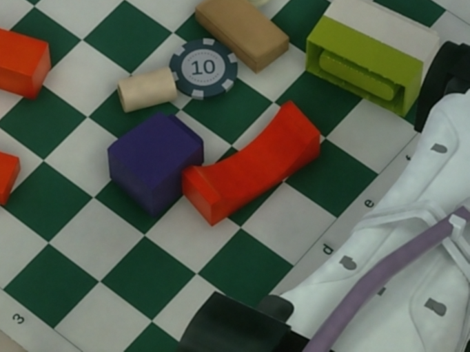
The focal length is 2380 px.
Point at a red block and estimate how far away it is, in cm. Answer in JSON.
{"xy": [212, 187], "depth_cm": 129.2}
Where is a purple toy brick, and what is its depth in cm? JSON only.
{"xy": [159, 153], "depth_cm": 129.5}
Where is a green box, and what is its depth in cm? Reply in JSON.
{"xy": [384, 65], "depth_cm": 131.9}
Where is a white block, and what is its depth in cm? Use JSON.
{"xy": [406, 32], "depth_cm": 133.1}
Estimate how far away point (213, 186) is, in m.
1.30
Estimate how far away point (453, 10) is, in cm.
137.5
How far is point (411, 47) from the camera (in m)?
1.32
